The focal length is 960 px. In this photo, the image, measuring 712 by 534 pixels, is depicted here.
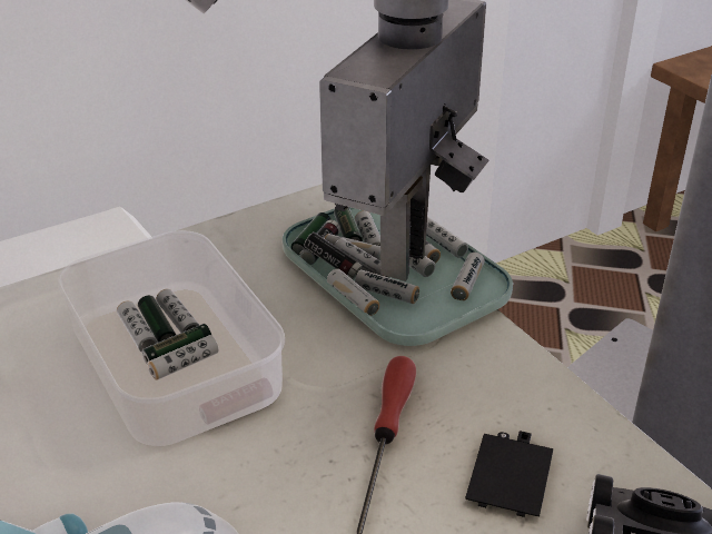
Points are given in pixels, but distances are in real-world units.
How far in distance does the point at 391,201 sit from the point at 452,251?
18.6cm

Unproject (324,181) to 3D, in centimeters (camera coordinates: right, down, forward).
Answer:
(-2.0, -5.3, 60.0)

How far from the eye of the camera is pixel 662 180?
2332 millimetres

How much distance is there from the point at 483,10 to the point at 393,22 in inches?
3.95

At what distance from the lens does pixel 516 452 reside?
600mm

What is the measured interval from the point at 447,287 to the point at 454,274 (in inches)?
0.79

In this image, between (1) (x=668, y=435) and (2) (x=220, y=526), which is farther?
(1) (x=668, y=435)

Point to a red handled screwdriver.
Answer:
[391, 405]

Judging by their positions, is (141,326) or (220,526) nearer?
(220,526)

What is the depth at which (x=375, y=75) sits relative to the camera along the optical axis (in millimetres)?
565

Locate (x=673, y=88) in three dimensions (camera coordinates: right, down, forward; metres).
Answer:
(0.731, -0.411, 2.212)

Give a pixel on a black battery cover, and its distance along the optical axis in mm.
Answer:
(518, 491), 576 mm

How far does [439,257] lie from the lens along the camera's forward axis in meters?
0.768

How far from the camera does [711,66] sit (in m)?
2.156

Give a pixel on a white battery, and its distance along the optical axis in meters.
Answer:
(383, 287), 0.727 meters

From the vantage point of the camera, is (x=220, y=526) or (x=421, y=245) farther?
(x=421, y=245)

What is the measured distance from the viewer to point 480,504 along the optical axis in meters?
0.570

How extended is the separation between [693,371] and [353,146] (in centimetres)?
56.5

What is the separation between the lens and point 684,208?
2.990ft

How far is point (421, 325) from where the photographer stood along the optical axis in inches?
27.75
